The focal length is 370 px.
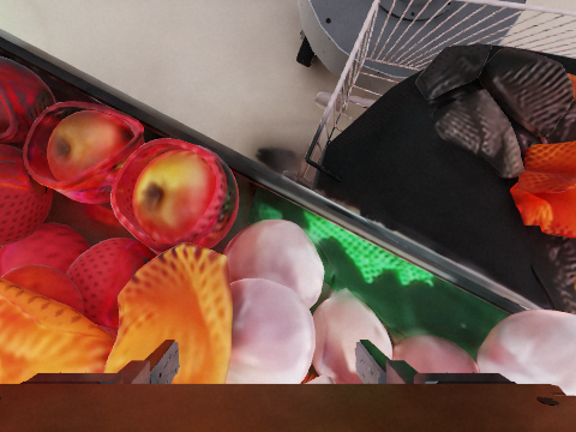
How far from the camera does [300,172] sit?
1.084 metres

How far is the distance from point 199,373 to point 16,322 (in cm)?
10.3

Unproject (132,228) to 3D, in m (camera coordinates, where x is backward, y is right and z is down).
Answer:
(-0.246, -0.105, 0.009)

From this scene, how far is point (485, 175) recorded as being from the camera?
542mm

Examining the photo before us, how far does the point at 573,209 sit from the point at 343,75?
36.2 centimetres

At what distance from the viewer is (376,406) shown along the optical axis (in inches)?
3.55

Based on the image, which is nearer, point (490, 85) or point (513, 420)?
point (513, 420)

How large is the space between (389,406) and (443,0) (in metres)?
1.024

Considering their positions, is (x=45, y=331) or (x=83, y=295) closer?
(x=45, y=331)

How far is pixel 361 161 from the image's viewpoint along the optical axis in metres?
0.585

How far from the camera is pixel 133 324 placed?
21.2 cm

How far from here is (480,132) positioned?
1.688 feet

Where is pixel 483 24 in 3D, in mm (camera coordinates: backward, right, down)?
(-909, 455, -449)

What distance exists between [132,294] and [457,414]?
196 mm

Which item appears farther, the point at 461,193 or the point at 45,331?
the point at 461,193

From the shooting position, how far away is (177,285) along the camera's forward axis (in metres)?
0.220

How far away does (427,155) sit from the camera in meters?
0.541
